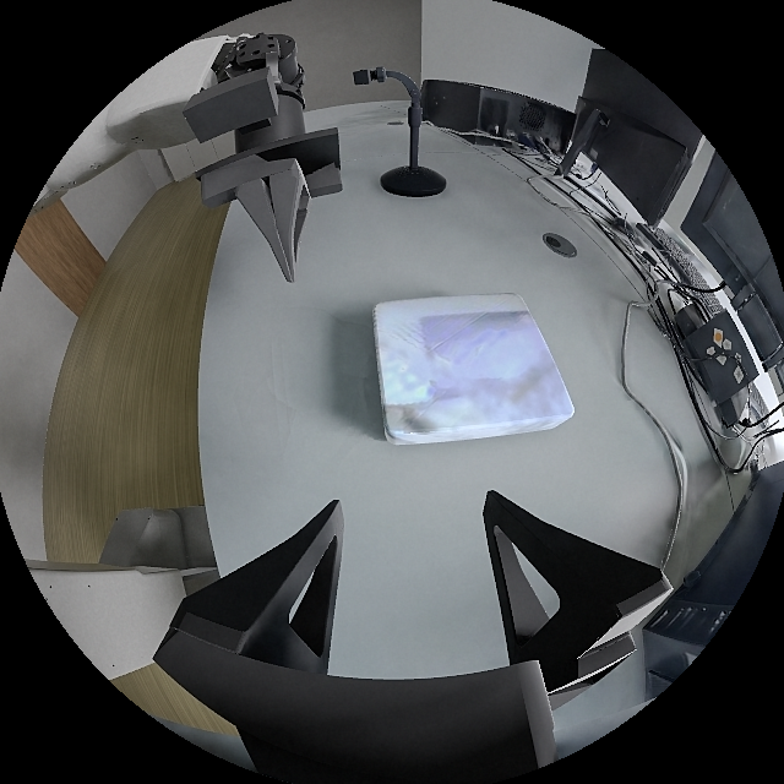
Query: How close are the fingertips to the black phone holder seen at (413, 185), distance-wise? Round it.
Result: 0.44 m
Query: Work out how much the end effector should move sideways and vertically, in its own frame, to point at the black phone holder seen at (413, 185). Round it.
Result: right 0.02 m / up 0.26 m
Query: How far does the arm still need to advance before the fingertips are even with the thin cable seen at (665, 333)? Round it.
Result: 0.18 m
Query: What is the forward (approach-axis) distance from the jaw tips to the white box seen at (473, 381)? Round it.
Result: 0.10 m
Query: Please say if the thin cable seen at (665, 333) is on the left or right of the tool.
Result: right
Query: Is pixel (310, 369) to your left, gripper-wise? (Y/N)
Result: Y
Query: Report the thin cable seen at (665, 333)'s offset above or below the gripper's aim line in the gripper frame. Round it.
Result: up 0.07 m
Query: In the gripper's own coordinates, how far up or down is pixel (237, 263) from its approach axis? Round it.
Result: up 0.13 m
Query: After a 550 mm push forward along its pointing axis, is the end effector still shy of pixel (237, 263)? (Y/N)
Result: N
